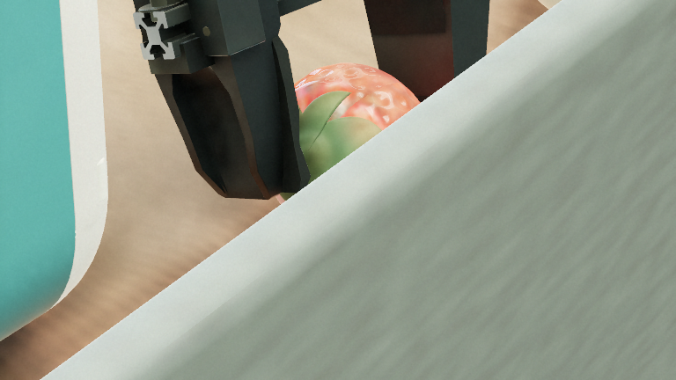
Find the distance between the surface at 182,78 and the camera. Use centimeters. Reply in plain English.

Around 44.2 centimetres.

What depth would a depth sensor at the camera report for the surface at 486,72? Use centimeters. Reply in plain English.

About 26.9 centimetres.

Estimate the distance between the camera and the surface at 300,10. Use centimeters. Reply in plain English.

It's about 55.5 centimetres away.

